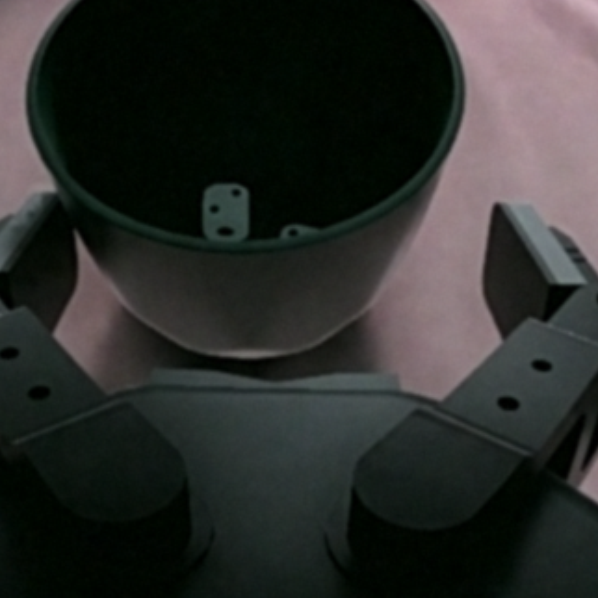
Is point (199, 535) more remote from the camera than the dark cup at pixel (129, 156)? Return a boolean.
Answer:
false
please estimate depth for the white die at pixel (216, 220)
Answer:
172 mm
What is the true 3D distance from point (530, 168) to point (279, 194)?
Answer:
73 mm
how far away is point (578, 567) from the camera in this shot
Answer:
64 mm
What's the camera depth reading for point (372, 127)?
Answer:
165 mm
